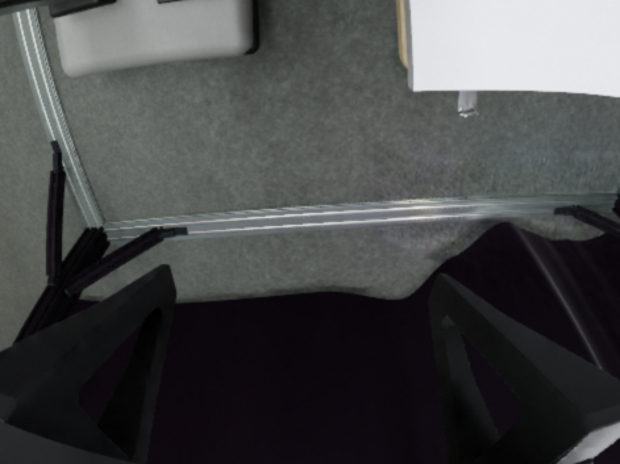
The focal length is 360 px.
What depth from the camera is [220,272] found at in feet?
4.29

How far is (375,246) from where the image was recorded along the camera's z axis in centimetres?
123.8

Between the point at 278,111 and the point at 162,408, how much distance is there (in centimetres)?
95.2

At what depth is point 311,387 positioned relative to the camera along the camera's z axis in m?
0.99

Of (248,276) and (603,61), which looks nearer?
(603,61)

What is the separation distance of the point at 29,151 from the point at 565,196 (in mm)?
1900

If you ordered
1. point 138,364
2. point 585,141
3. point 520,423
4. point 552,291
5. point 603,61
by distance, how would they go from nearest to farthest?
point 520,423 → point 138,364 → point 603,61 → point 552,291 → point 585,141

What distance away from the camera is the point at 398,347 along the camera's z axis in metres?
1.16

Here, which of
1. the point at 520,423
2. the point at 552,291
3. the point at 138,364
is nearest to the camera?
the point at 520,423

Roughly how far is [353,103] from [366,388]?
32.29 inches

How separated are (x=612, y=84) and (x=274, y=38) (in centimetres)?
76.7

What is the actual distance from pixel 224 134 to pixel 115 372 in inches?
34.68

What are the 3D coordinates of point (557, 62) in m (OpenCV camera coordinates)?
(0.244, -0.168, 0.273)

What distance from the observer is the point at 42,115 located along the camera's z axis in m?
0.89

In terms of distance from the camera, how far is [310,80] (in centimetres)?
90.0

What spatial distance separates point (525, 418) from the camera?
0.06 metres

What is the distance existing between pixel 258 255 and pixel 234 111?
0.52 meters

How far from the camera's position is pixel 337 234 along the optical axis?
120.6 centimetres

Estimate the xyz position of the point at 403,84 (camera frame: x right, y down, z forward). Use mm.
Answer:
(252, -397, 902)

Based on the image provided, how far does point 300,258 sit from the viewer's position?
1.27 metres

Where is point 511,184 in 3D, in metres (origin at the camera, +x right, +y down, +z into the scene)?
(0.675, -0.160, 1.084)

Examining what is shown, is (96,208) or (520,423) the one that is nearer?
(520,423)

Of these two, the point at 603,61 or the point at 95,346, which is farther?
the point at 603,61
